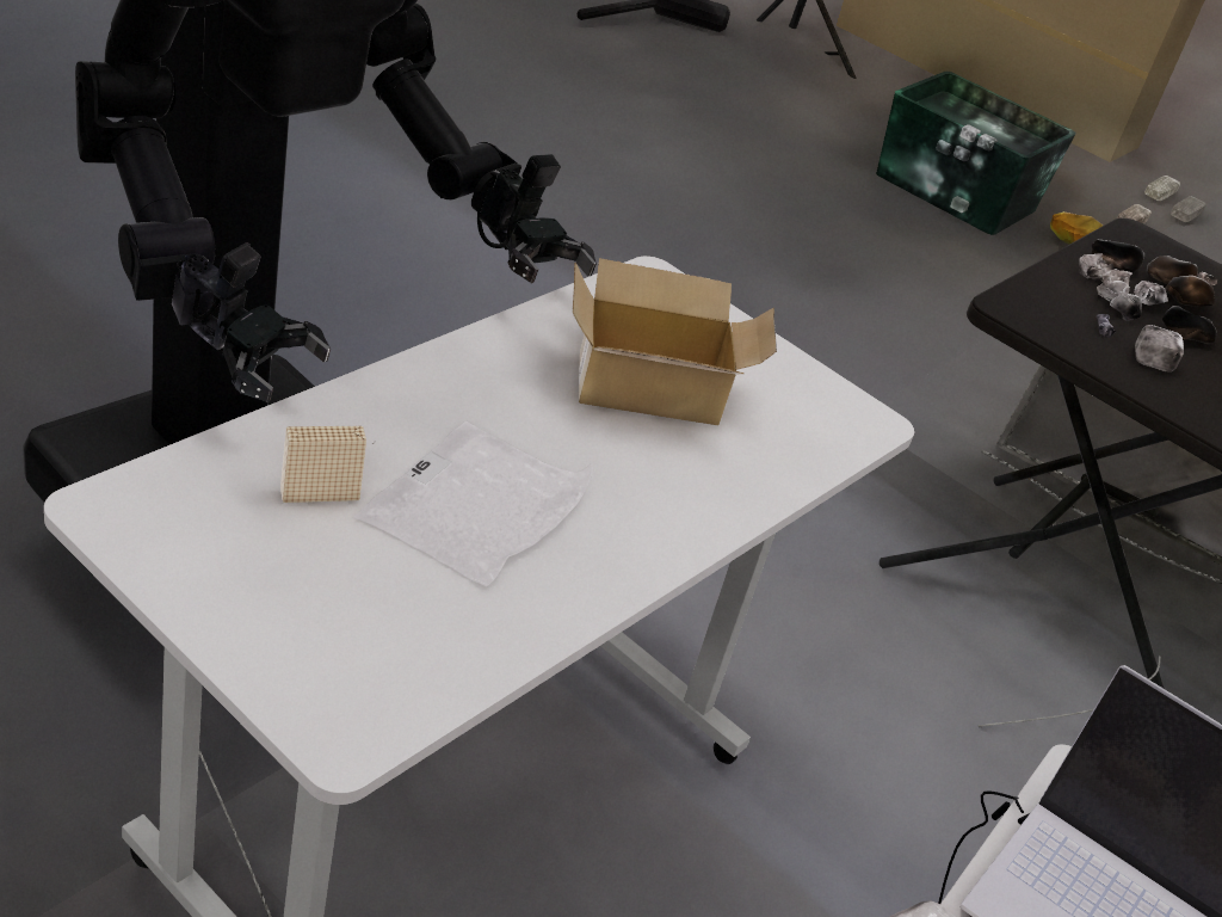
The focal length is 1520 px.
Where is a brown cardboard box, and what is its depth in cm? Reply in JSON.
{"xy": [680, 326], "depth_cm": 235.8}
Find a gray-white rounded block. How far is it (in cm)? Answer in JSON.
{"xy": [1161, 356], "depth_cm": 281.8}
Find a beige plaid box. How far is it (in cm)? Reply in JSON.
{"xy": [328, 454], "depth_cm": 194.7}
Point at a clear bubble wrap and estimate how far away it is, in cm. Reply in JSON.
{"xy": [479, 514], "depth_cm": 203.7}
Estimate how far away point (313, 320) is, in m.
3.72
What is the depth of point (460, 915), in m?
2.48
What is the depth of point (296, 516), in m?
1.97
